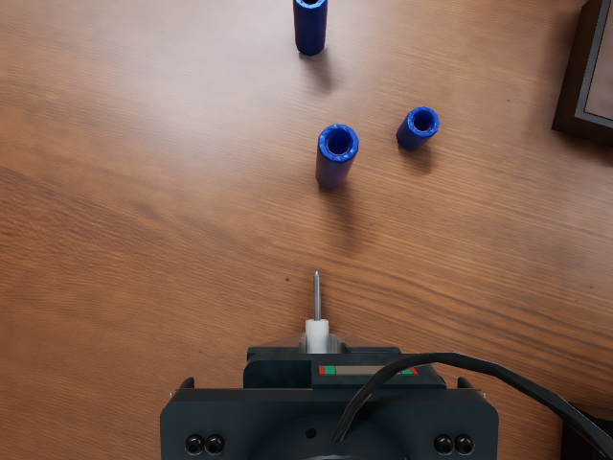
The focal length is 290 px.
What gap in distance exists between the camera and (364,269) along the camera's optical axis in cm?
20.4

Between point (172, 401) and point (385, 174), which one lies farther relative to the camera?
point (385, 174)

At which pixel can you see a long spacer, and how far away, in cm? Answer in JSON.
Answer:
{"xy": [331, 157], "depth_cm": 15.2}

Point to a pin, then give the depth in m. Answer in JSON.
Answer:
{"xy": [317, 324], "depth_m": 0.182}

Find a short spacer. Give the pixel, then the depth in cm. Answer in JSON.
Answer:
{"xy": [407, 136], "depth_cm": 19.5}

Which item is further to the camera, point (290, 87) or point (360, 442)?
point (290, 87)

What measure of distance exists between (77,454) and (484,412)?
0.819 feet

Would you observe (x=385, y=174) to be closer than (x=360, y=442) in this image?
No

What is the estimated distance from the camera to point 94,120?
0.217 m

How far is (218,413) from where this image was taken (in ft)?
0.285

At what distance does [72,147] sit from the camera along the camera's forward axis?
0.705 ft

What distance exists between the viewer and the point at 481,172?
0.690 ft

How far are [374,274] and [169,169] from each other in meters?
0.167

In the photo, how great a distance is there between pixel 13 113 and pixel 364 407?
1.003 feet

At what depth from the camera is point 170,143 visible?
0.215 meters

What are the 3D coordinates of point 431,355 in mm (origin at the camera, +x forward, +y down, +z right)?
(66, 28, 28)

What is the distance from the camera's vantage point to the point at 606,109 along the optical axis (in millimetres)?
193

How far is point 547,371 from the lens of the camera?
0.195m

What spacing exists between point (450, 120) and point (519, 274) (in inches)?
4.75

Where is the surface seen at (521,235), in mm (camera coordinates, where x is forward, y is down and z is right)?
(205, 4, 152)
